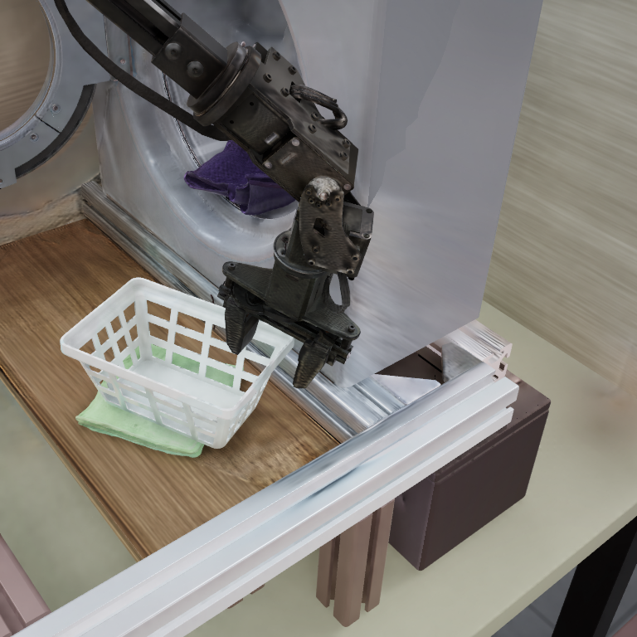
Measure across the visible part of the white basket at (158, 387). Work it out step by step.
True span ≈ 10.2 cm
Edge pixels: (145, 418), (196, 297)
Apparent span = √((196 − 145)² + (418 − 297)²) = 131 px
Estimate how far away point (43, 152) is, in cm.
77.9
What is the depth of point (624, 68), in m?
0.797
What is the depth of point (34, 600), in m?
0.510
